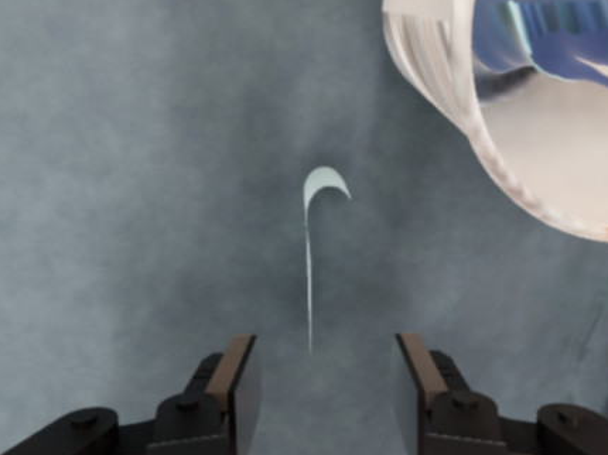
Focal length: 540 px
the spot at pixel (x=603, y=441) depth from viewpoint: 9.3 cm
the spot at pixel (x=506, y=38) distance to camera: 11.2 cm
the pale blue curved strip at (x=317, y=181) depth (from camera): 16.0 cm
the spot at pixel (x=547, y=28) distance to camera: 9.4 cm
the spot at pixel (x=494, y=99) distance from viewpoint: 16.3 cm
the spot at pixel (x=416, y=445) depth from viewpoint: 11.8 cm
